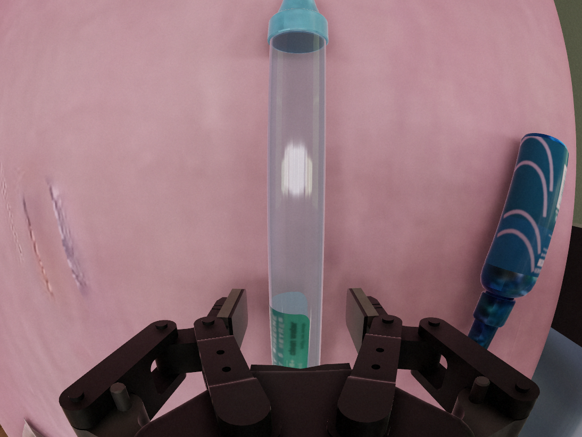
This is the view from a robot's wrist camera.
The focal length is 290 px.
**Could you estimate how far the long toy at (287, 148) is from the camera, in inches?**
~5.0 in

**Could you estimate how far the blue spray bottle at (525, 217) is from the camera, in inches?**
~5.2 in

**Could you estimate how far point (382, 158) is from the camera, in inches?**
~6.3 in

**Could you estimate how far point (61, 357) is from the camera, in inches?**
~7.1 in

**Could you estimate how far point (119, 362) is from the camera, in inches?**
~2.9 in

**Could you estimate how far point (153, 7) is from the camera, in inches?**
~5.7 in

